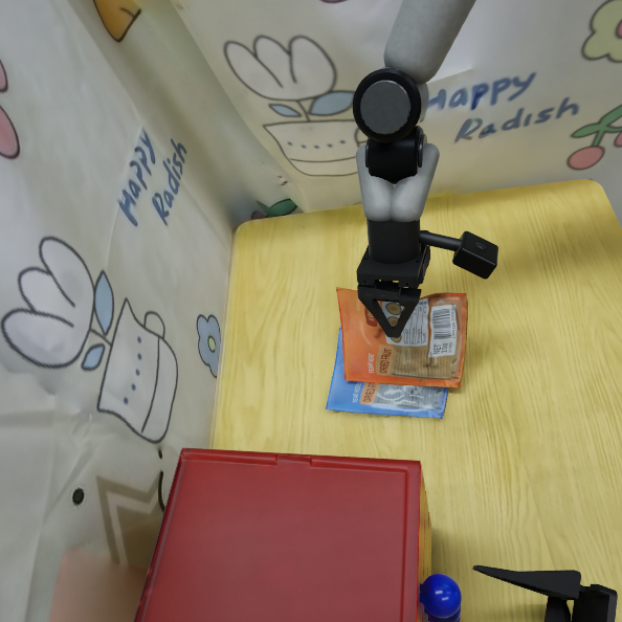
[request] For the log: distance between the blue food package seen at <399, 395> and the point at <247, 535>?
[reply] 12.6 in
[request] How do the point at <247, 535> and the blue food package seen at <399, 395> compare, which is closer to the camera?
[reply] The point at <247, 535>
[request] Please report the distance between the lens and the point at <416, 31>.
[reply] 17.8 in
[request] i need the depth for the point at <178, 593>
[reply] 16.0 in
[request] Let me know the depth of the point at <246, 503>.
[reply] 17.2 in
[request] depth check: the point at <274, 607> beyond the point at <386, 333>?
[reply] No
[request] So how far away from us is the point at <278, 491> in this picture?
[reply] 17.1 in
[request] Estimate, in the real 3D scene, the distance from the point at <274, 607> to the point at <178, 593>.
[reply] 3.1 in
